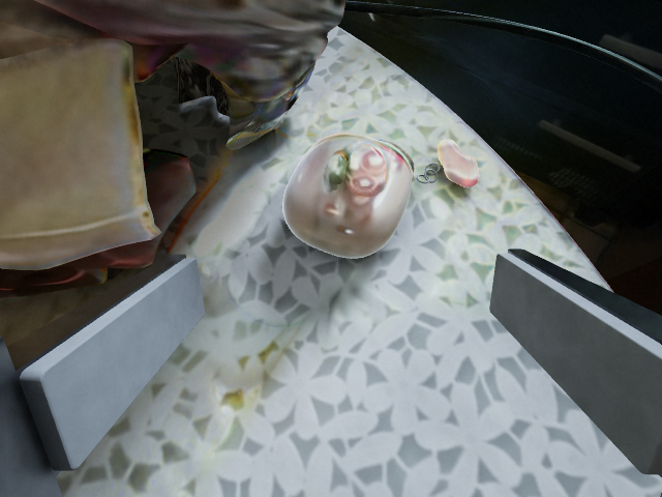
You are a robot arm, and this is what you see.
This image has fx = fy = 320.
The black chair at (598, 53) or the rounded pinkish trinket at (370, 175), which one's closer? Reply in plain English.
I'd say the rounded pinkish trinket.
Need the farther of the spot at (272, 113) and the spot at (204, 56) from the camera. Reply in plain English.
The spot at (272, 113).
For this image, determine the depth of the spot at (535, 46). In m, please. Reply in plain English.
It's about 0.639 meters away.
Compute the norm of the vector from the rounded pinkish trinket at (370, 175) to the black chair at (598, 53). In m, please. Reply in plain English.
Straight line: 0.190 meters.
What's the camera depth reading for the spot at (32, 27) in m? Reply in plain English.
It's about 0.062 meters away.
